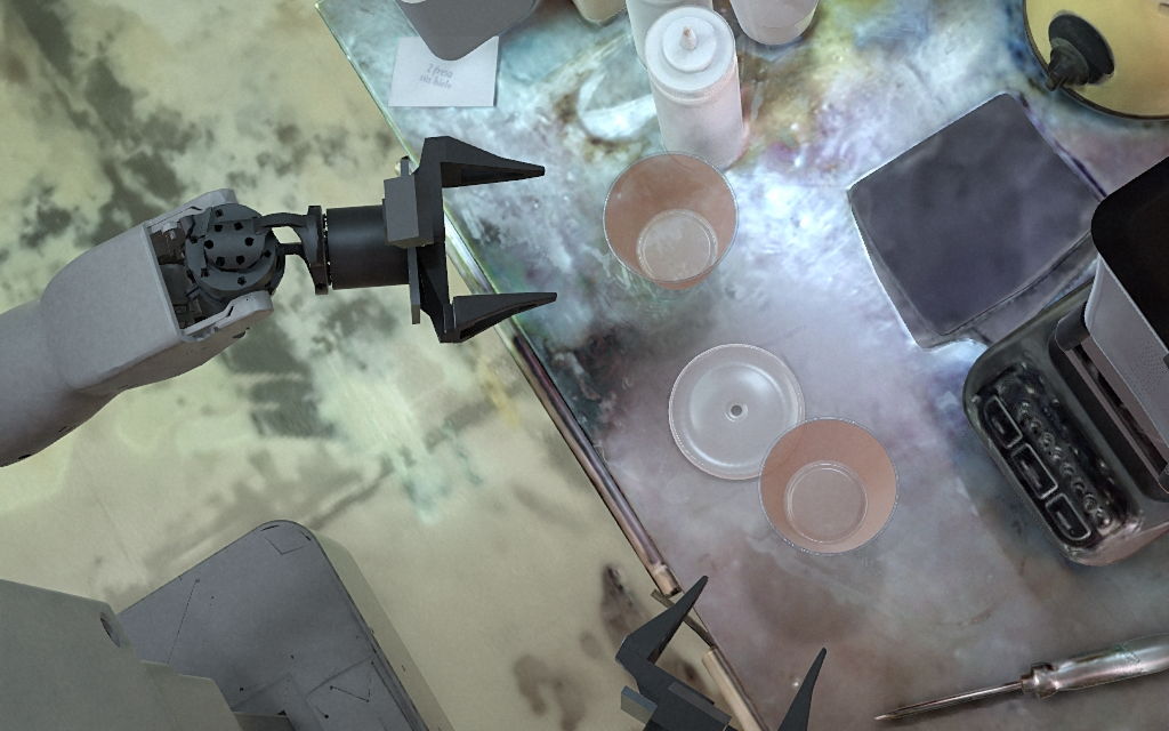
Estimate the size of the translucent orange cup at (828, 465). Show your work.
Real size ≈ 9.6 cm
Edge pixels: (828, 415), (828, 557)
Size in the image = 557 - 415 = 142 px
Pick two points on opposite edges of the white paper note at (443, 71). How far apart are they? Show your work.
Real size ≈ 7.7 cm
Edge pixels: (394, 71), (495, 71)
Size in the image = 495 - 394 = 101 px
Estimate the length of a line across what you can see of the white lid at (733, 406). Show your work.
Real size ≈ 9.8 cm
Edge pixels: (689, 460), (775, 356)
Size in the image = √((775 - 689)² + (460 - 356)²) = 135 px
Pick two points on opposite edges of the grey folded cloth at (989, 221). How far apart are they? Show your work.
Real size ≈ 16.0 cm
Edge pixels: (884, 288), (1072, 170)
Size in the image = √((1072 - 884)² + (288 - 170)²) = 222 px
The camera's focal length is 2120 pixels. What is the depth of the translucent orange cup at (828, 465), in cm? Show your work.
Depth = focal length × real size / size in the image = 2120 × 9.6 / 142 = 143.3 cm
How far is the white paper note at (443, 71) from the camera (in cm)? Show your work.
Depth = focal length × real size / size in the image = 2120 × 7.7 / 101 = 161.6 cm
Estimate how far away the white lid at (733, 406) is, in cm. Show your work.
Depth = focal length × real size / size in the image = 2120 × 9.8 / 135 = 153.9 cm
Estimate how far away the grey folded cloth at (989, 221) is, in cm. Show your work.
Depth = focal length × real size / size in the image = 2120 × 16.0 / 222 = 152.8 cm
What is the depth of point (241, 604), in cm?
233.0
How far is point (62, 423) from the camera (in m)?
1.567
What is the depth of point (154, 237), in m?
1.490
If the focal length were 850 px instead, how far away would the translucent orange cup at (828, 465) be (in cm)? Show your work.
Depth = focal length × real size / size in the image = 850 × 9.6 / 142 = 57.5 cm
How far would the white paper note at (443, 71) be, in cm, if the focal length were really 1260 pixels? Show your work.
Depth = focal length × real size / size in the image = 1260 × 7.7 / 101 = 96.1 cm
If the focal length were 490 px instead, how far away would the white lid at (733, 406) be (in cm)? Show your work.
Depth = focal length × real size / size in the image = 490 × 9.8 / 135 = 35.6 cm
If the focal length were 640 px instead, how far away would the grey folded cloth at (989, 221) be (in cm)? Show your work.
Depth = focal length × real size / size in the image = 640 × 16.0 / 222 = 46.1 cm
